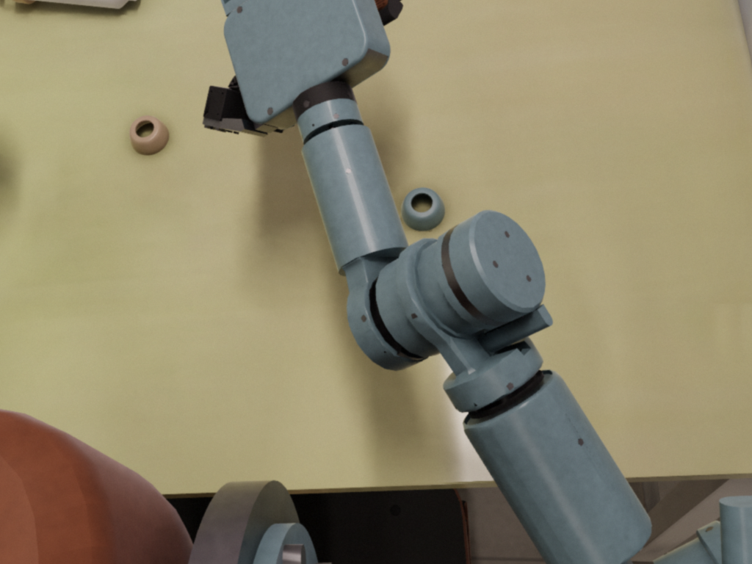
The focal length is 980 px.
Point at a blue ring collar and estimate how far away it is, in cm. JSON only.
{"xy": [418, 224], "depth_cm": 83.0}
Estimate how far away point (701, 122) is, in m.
0.829
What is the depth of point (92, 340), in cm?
85.8
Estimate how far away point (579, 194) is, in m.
0.825
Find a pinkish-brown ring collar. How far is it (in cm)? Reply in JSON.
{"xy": [160, 139], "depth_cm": 91.4}
